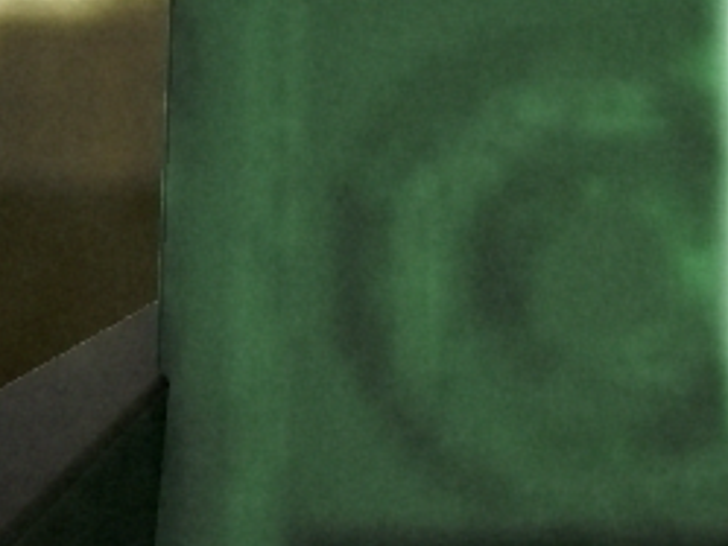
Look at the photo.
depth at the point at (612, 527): 88 millimetres
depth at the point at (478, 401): 89 millimetres
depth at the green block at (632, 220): 89 millimetres
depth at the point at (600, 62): 90 millimetres
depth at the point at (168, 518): 89 millimetres
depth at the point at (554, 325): 89 millimetres
